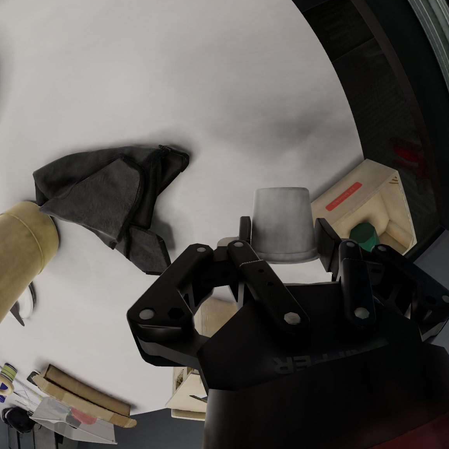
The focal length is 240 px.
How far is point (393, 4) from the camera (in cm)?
13.1
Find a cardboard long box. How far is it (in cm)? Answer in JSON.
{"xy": [87, 395], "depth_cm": 38.7}
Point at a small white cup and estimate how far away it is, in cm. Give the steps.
Position in the image: (294, 228)
Edges: (282, 187), (286, 264)
Apparent span = sqrt((286 - 282)**2 + (264 - 187)**2) = 77 px
Physical span ~ 4.6 cm
Distance = focal length * physical span / apparent span = 240 * 4.6 / 77 = 14.3 cm
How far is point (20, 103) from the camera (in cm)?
19.9
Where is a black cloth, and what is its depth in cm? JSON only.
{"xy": [106, 179], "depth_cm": 21.6}
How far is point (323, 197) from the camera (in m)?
0.284
